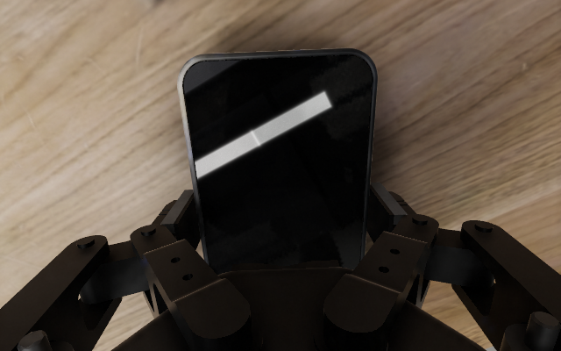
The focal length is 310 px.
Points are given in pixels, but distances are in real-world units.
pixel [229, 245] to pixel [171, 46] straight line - 10 cm.
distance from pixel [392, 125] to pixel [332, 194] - 6 cm.
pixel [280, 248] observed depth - 15 cm.
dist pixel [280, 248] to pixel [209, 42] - 10 cm.
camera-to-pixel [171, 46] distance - 15 cm.
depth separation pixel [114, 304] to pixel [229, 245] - 4 cm.
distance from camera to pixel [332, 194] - 14 cm.
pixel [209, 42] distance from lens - 15 cm.
